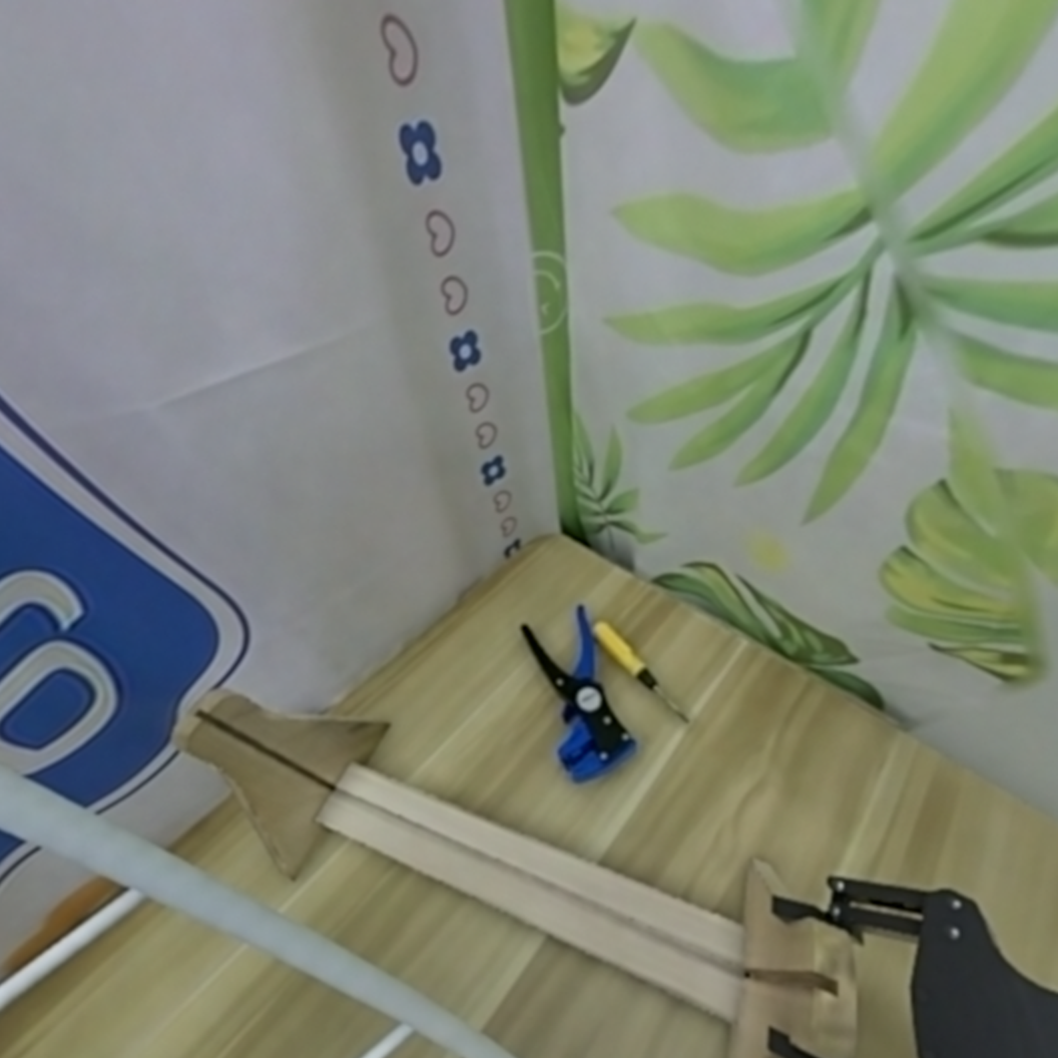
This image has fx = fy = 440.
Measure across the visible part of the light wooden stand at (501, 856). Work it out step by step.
Real size ≈ 36.3 cm
Endpoints: (209, 692), (854, 1054)
Size in the image = √((854 − 209)² + (1054 − 692)²) = 740 px
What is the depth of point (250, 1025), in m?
0.31
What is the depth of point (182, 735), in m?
0.27
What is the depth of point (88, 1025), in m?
0.32
